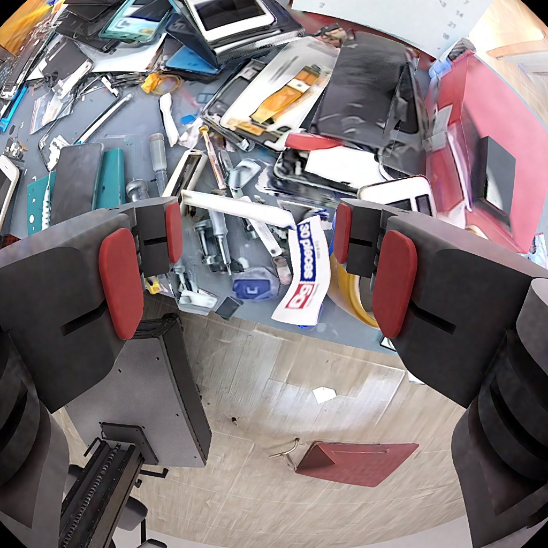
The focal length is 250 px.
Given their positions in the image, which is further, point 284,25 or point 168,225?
point 284,25

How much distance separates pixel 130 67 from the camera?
0.679ft

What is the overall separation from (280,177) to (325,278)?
0.347ft

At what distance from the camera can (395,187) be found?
0.202m

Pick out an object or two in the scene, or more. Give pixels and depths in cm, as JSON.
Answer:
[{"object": "dark grey panel", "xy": [373, 74], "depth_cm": 20.3}]

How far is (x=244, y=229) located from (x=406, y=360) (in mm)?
202

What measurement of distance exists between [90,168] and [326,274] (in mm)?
272

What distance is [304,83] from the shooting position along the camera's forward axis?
210mm

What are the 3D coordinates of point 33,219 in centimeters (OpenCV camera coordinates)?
(-31.0, -7.1, 21.9)

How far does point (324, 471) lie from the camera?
1159mm

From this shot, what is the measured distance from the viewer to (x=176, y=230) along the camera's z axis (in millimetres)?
139

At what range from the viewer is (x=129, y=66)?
0.678 ft

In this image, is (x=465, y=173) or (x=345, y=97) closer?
(x=465, y=173)

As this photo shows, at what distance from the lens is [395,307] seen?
72 mm

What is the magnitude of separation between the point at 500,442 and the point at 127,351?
2.470 ft

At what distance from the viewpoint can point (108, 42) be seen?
0.595 ft

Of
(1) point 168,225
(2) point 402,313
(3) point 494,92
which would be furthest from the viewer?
(3) point 494,92

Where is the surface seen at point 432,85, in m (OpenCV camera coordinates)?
(0.215, -0.255, 0.230)
